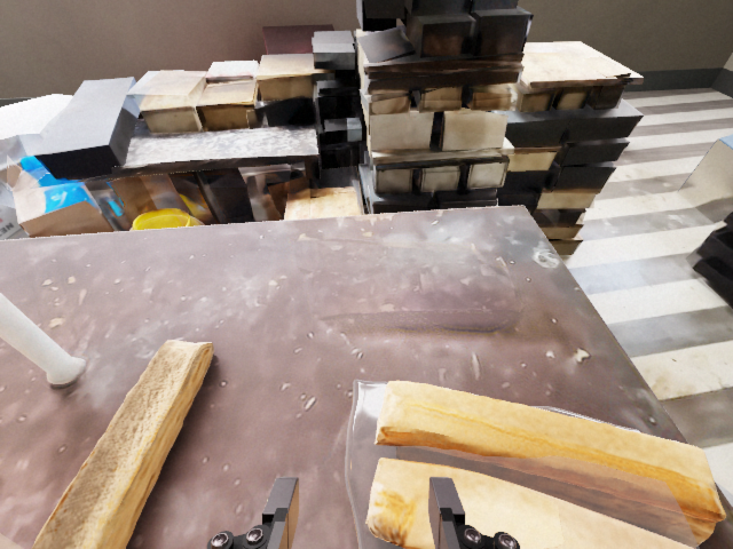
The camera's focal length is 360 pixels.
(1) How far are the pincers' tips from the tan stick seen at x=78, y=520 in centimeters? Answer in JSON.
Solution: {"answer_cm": 17.9}
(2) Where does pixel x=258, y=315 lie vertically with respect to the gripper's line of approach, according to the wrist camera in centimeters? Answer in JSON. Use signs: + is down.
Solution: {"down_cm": -1.8}
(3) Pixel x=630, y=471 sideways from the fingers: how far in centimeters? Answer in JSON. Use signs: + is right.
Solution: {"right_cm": 14.6}
